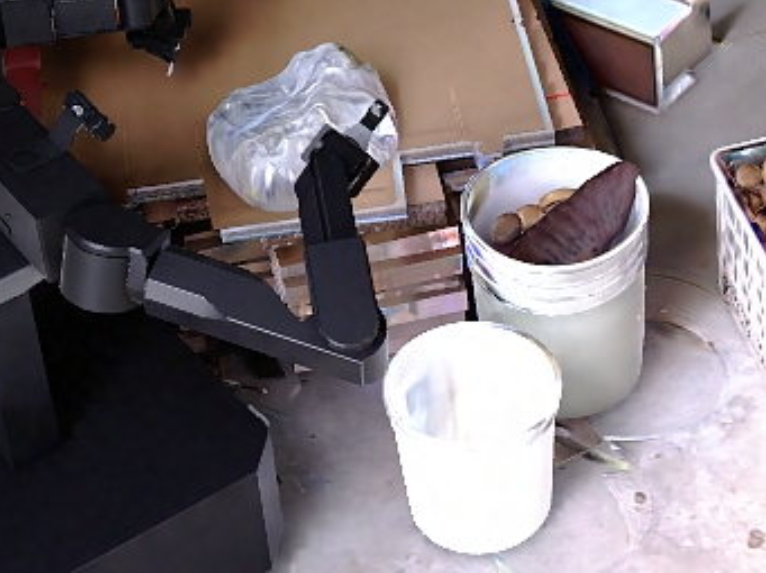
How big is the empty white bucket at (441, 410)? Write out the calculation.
Real size ≈ 35.3 cm
Opposite edges: (471, 321), (471, 552)
Size in the image = 552 − 321 = 231 px
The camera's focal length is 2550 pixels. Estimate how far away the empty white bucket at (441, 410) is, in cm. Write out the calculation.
Depth = focal length × real size ÷ size in the image = 2550 × 35.3 ÷ 231 = 389.7 cm
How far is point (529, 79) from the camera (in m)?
4.345
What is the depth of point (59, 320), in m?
4.062
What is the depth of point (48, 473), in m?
3.788
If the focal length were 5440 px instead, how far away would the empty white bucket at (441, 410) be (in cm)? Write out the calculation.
Depth = focal length × real size ÷ size in the image = 5440 × 35.3 ÷ 231 = 831.3 cm
